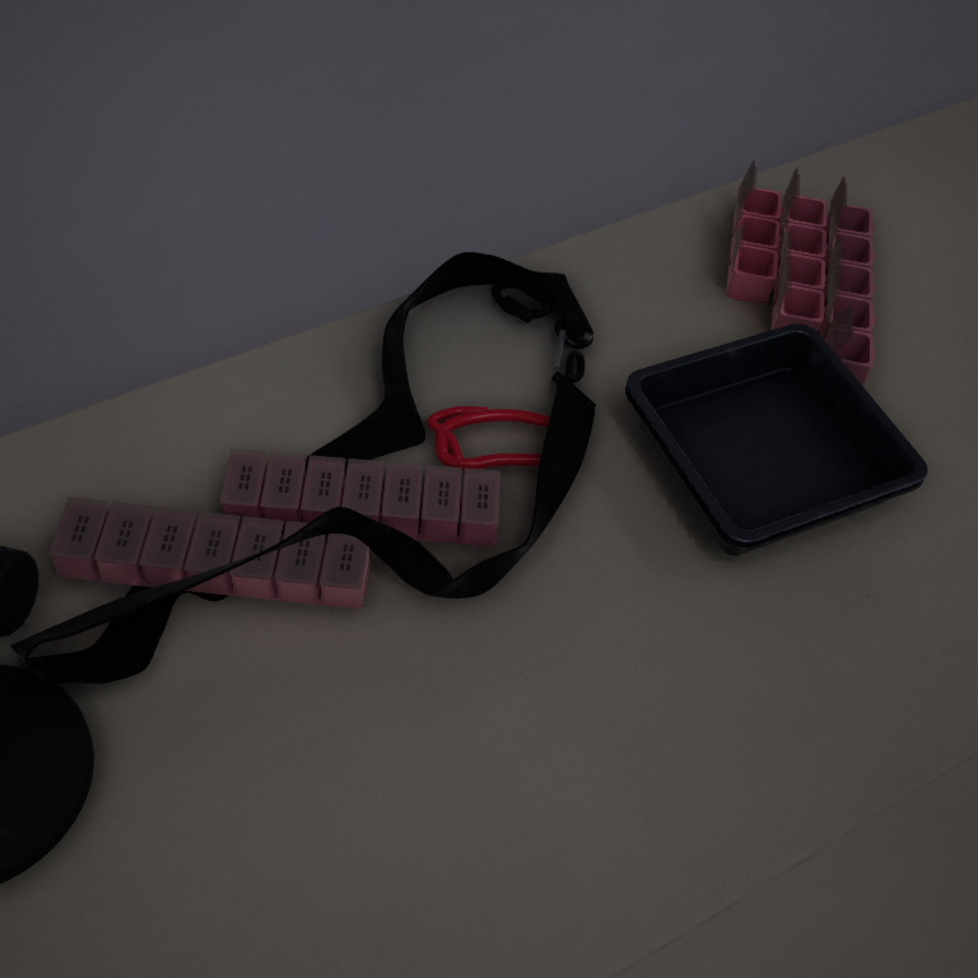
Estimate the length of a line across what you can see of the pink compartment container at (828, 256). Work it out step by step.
Actual size ≈ 8.5 cm
Edge pixels: (729, 264), (873, 279)
Size in the image = √((873 − 729)² + (279 − 264)²) = 145 px
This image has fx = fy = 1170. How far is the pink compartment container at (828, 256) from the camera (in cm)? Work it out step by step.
Depth = focal length × actual size / size in the image = 1170 × 8.5 / 145 = 68.6 cm
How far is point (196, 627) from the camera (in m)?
0.53
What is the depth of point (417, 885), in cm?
46.3
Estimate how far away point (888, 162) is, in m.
0.77
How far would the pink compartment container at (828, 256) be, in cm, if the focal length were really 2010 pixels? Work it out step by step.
Depth = focal length × actual size / size in the image = 2010 × 8.5 / 145 = 117.8 cm
